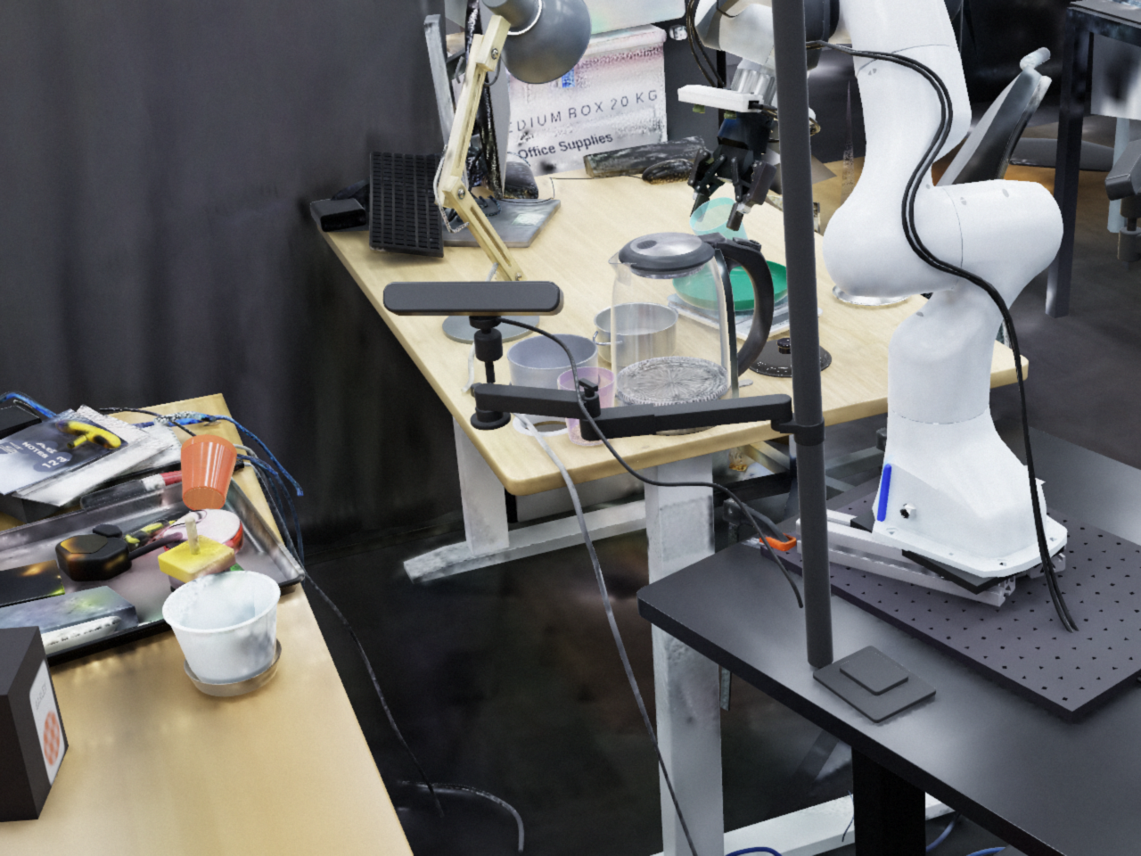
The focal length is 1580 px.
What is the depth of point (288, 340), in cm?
317.1
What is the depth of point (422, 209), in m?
2.797
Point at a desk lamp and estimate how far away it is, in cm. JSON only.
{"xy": [531, 41], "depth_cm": 227.5}
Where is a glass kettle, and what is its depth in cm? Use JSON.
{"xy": [652, 299], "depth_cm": 195.4}
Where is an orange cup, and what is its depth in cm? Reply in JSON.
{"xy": [208, 455], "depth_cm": 207.4}
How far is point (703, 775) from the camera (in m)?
2.307
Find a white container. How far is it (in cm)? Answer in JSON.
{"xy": [238, 613], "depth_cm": 177.9}
